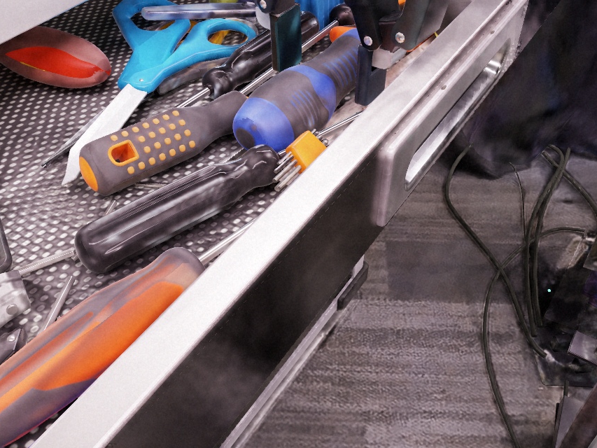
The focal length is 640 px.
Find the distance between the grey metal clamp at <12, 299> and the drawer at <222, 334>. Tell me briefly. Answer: 110 mm or so.
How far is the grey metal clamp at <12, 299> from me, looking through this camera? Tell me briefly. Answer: 272 mm.
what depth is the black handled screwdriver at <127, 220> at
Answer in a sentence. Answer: I'd say 291 mm.
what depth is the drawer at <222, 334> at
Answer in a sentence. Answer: The depth is 220 mm.
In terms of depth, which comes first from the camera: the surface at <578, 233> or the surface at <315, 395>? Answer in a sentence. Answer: That would be the surface at <315, 395>.
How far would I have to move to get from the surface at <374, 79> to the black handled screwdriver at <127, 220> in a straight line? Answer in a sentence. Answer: My estimate is 156 mm.
